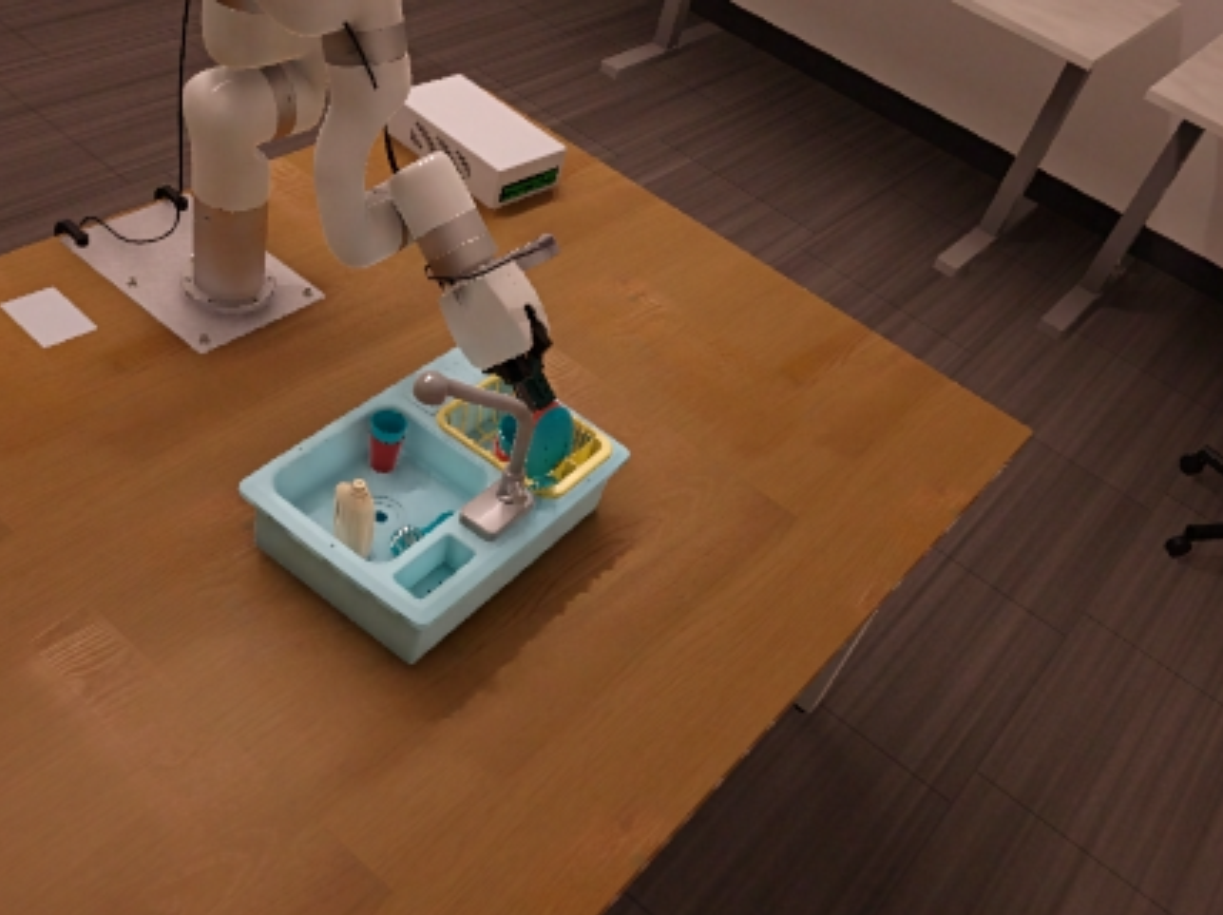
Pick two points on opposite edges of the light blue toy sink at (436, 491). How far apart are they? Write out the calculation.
Real size ~ 27.0 cm
Opposite edges: (362, 404), (511, 578)
Size in pixels = sqrt((511 - 362)**2 + (578 - 404)**2) = 229 px
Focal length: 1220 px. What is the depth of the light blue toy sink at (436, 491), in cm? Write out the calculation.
Distance = focal length * real size / size in pixels = 1220 * 27.0 / 229 = 143.8 cm
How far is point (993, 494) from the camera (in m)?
2.957
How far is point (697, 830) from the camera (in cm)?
212.3
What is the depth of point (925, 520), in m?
1.673
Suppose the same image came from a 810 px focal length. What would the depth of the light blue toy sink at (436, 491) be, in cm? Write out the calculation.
Distance = focal length * real size / size in pixels = 810 * 27.0 / 229 = 95.5 cm
